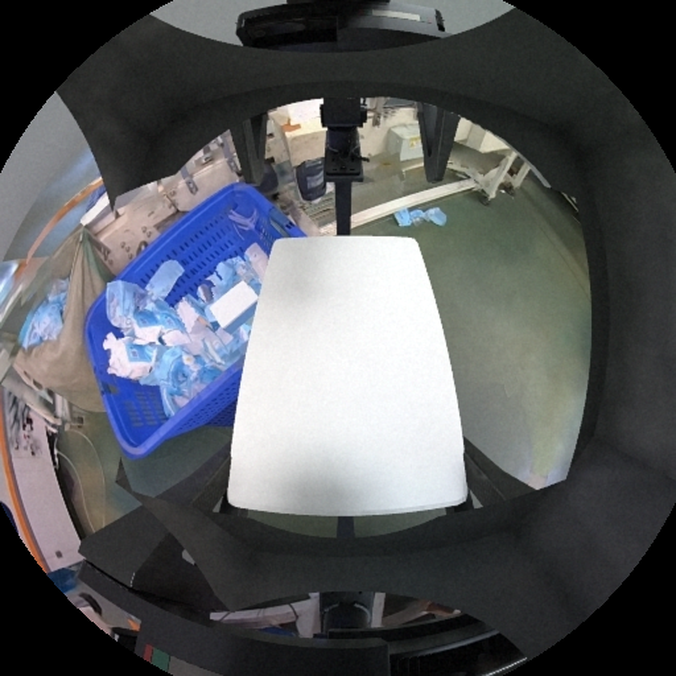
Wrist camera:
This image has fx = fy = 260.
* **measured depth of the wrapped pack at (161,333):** 63.7 centimetres
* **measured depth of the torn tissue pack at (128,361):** 56.9 centimetres
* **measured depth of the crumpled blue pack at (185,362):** 62.5 centimetres
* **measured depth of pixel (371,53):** 0.8 centimetres
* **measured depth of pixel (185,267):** 73.3 centimetres
